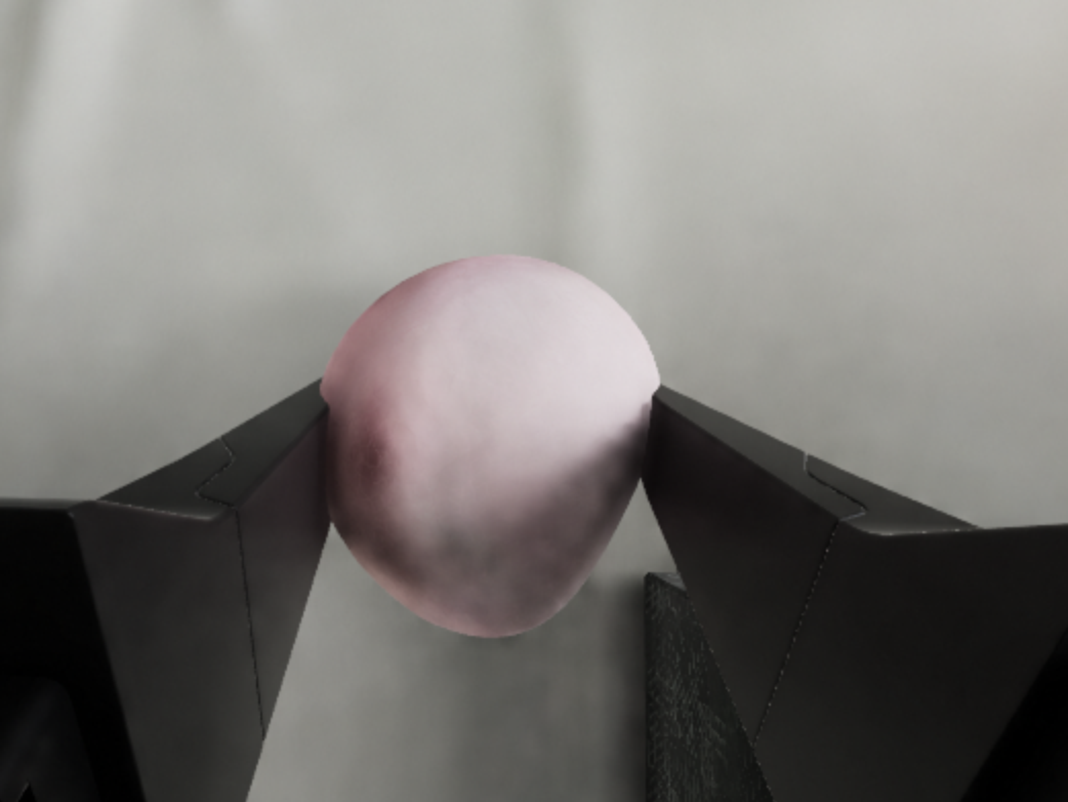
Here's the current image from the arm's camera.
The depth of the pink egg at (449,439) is 8 centimetres.
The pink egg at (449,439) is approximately 6 centimetres in width.
